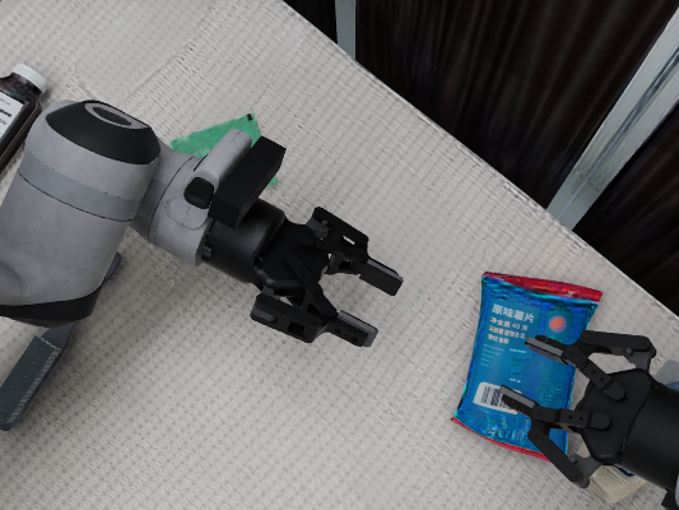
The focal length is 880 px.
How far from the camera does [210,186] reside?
0.714 metres

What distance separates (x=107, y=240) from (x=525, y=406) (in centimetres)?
37.5

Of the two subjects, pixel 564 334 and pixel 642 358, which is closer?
pixel 642 358

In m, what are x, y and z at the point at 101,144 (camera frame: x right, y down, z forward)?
(-0.179, -0.083, 0.661)

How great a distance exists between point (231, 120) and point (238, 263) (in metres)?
0.269

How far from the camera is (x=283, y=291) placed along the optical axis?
30.19 inches

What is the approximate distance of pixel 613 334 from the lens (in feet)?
2.400

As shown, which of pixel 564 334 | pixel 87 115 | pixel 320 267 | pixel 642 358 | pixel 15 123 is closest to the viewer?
pixel 87 115

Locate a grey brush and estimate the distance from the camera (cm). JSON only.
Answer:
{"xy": [36, 369], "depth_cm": 87.4}

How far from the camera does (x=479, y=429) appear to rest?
0.861 metres

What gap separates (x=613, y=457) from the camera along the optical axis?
27.17 inches

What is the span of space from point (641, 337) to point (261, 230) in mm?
330

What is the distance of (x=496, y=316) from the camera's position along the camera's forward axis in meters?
0.878

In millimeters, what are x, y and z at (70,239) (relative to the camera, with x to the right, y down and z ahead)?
(-204, -12, 671)

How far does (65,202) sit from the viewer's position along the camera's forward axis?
2.174 ft

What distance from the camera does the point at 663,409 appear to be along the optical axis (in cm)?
66.2

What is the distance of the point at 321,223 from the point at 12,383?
0.346m

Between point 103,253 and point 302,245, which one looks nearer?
point 103,253
